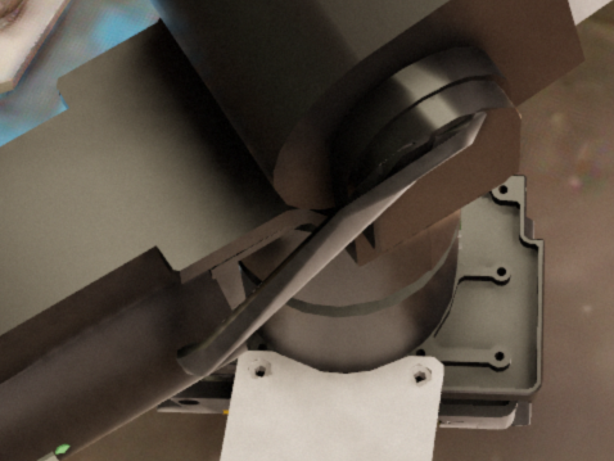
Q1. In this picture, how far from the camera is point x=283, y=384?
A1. 517 mm

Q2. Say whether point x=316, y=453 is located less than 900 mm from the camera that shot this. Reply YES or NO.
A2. YES

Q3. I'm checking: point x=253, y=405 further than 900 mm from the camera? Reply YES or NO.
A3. NO

